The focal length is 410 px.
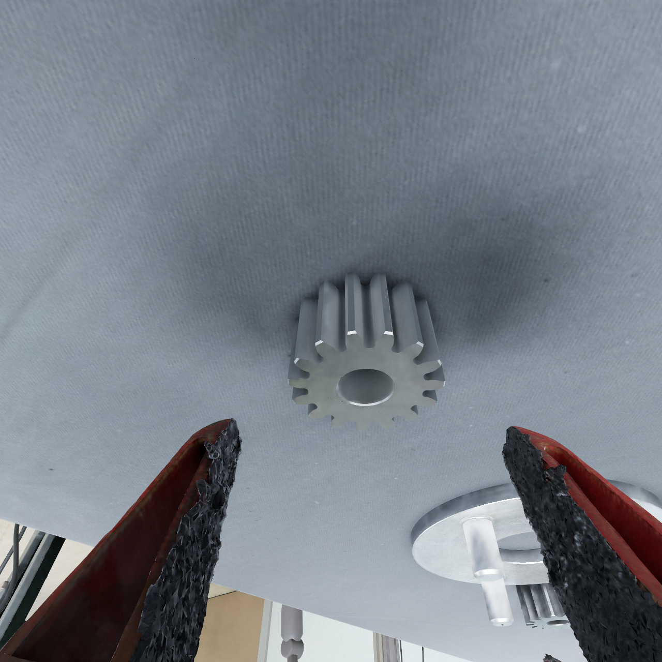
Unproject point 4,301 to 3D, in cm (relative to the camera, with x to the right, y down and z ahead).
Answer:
(-10.0, -0.9, 12.6)

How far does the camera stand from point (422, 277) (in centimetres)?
11.6

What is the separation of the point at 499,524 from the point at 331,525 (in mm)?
91

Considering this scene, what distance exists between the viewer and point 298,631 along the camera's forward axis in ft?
3.915

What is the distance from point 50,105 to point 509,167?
102 millimetres

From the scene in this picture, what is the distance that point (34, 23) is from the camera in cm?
7.8

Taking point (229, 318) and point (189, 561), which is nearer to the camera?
point (189, 561)

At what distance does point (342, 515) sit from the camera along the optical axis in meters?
0.227

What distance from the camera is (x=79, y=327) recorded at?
132 millimetres

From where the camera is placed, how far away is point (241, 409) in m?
0.161

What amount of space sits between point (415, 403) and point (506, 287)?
0.042 m

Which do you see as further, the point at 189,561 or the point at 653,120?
the point at 653,120

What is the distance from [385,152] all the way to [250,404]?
0.344 feet

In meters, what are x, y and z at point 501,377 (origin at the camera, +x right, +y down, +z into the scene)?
(0.060, 0.016, 0.145)

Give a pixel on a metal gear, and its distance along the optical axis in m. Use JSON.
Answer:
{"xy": [349, 366], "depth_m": 0.105}

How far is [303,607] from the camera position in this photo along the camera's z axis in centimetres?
36.2

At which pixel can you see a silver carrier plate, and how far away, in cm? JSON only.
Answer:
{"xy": [441, 538], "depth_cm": 22.6}

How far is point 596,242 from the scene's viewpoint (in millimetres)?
107

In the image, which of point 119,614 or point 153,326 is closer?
point 119,614
